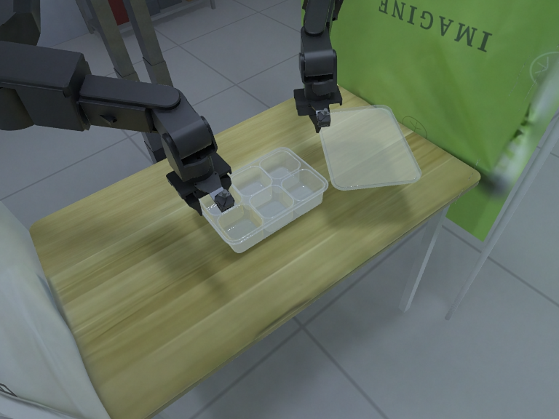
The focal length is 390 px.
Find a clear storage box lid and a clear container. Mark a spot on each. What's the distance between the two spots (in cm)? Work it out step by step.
Clear storage box lid: pixel (370, 142), depth ≈ 90.8 cm
Clear container: pixel (247, 219), depth ≈ 93.7 cm
Offset in the image plane ≈ 33.8 cm
Depth offset = 93.7 − 90.8 = 2.9 cm
Straight-line distance = √(offset in the image plane² + depth offset²) = √(33.8² + 2.9²) = 33.9 cm
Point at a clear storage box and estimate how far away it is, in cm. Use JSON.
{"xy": [276, 224], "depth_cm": 88.6}
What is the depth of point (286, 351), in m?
1.472
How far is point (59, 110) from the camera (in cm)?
60.2
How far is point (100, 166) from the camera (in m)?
2.235
